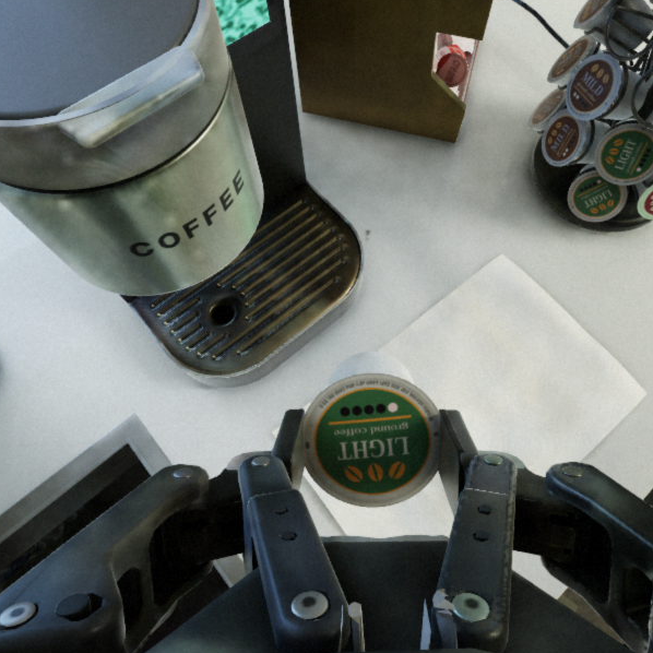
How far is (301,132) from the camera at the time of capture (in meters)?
0.578

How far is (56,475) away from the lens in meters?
0.455

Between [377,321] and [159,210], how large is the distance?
0.971 ft

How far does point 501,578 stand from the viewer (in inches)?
3.48

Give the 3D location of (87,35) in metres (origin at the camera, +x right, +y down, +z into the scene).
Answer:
(-0.084, -0.103, 0.186)

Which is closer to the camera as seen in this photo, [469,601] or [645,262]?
[469,601]

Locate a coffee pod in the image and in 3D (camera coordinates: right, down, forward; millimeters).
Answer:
(398,423), at (24, 32, 176)

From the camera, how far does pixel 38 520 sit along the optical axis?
1.499 ft

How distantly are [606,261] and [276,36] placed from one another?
37.2cm

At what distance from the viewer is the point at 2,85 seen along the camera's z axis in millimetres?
179

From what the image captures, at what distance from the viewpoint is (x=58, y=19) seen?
190mm

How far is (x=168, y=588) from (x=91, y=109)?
0.145 m

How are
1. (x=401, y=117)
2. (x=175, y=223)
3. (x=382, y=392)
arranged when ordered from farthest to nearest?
(x=401, y=117), (x=175, y=223), (x=382, y=392)

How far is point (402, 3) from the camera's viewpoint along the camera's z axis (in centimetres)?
43.1

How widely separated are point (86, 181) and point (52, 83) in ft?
0.112

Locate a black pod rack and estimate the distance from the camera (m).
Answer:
(551, 181), 0.515 m

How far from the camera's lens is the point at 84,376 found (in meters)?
0.487

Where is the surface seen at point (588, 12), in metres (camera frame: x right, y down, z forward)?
(0.210, -0.253, 0.398)

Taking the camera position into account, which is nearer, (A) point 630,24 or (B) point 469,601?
(B) point 469,601
